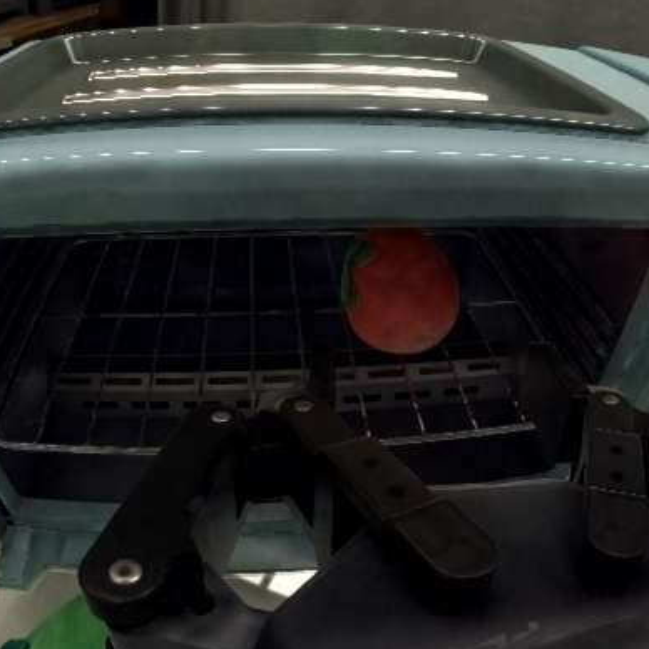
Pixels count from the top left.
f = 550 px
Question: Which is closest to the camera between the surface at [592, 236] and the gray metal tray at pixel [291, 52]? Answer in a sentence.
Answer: The surface at [592, 236] is closer.

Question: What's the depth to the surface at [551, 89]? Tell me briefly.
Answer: Roughly 179 mm from the viewpoint.

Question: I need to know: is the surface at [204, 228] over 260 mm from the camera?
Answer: no

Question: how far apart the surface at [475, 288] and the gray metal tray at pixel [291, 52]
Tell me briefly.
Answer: Roughly 176 mm in a straight line.

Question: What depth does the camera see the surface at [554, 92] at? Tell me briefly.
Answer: Approximately 177 mm.

